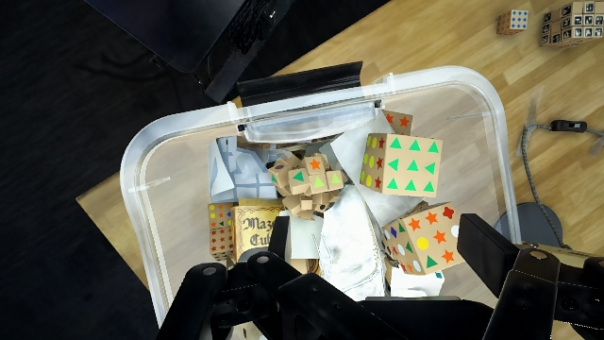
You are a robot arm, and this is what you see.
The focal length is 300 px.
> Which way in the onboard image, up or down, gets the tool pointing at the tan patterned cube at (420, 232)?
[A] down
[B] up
A
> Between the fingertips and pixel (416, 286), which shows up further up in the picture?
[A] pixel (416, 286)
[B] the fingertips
B
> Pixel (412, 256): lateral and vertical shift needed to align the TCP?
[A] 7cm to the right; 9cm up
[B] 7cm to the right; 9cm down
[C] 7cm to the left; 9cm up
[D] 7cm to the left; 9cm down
B
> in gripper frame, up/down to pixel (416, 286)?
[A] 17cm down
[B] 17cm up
A
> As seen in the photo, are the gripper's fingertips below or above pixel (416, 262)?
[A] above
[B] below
A
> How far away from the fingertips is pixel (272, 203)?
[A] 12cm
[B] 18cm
B
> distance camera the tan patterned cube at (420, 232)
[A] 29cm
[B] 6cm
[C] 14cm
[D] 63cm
A
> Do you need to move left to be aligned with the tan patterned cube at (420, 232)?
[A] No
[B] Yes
A
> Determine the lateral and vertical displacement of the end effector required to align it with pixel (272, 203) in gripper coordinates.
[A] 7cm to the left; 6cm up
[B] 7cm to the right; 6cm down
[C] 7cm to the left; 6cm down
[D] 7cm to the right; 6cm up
C
